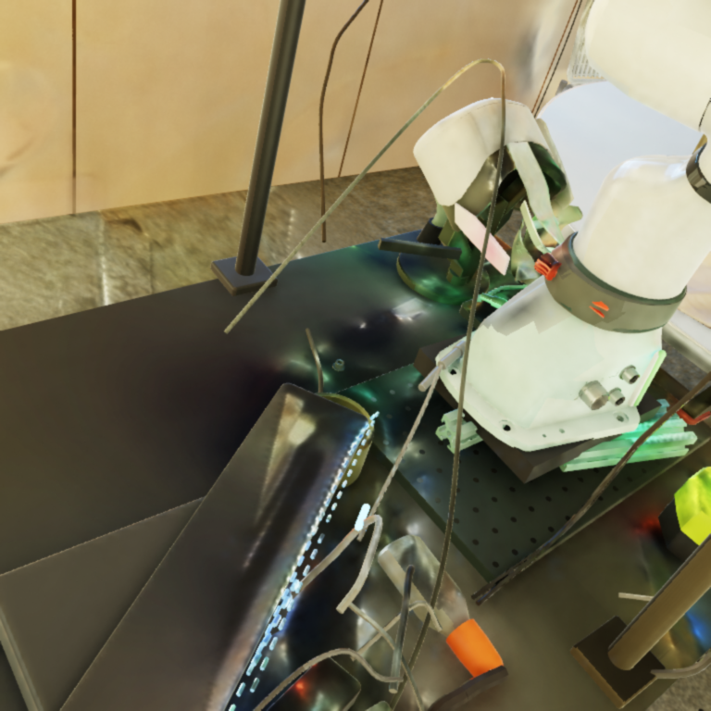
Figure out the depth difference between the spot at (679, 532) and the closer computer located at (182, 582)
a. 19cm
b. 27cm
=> a
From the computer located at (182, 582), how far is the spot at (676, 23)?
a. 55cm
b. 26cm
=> a
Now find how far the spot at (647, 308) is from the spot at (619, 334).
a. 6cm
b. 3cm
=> b
